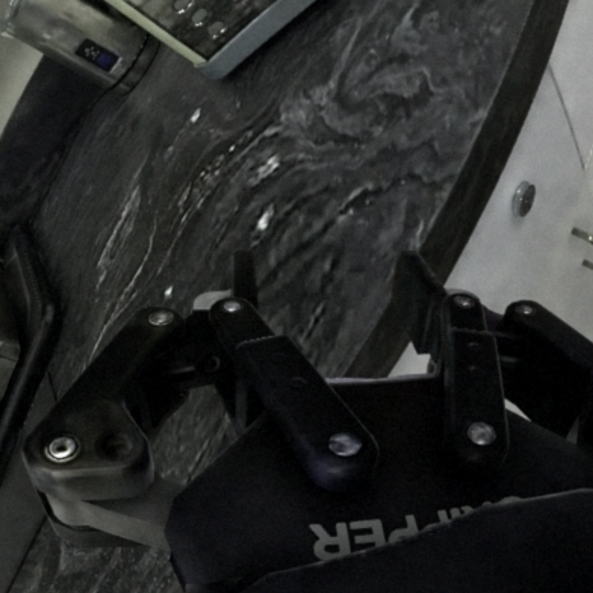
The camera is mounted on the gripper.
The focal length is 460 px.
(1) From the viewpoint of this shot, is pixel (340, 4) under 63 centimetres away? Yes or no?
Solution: Yes
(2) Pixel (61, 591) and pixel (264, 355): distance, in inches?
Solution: 15.0 inches
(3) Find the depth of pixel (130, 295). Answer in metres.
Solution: 0.357 metres
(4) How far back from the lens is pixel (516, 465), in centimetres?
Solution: 7.8 centimetres
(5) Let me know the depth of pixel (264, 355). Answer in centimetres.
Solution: 9.6 centimetres
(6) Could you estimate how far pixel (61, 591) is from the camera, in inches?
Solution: 12.3 inches
